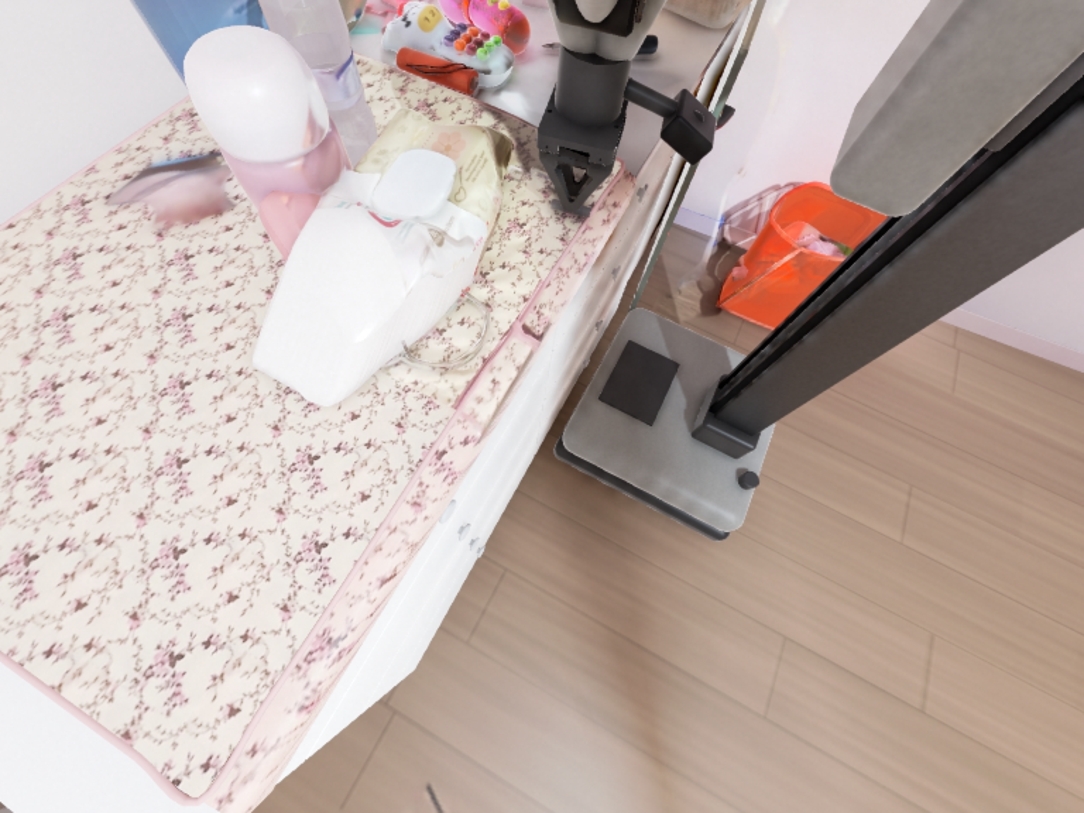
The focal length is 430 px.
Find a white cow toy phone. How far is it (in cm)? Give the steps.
Position in the image: (417, 28)
Opposite edges: (394, 21), (512, 67)
Size in pixels = √((512 − 394)² + (67 − 21)²) = 127 px
Real size ≈ 16.3 cm
Depth = focal length × real size ÷ size in pixels = 430 × 16.3 ÷ 127 = 55.2 cm
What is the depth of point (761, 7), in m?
0.737
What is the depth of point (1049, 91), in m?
0.346
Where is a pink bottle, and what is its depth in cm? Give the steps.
Position in the image: (294, 202)
Opposite edges: (252, 203), (345, 150)
Size in pixels = √((345 − 252)² + (203 − 150)²) = 107 px
Real size ≈ 9.5 cm
Depth = focal length × real size ÷ size in pixels = 430 × 9.5 ÷ 107 = 38.2 cm
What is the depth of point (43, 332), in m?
0.377
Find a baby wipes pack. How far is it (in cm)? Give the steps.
Position in the image: (432, 157)
Opposite edges: (364, 154), (502, 186)
Size in pixels = √((502 − 364)² + (186 − 154)²) = 142 px
Real size ≈ 13.2 cm
Depth = focal length × real size ÷ size in pixels = 430 × 13.2 ÷ 142 = 40.0 cm
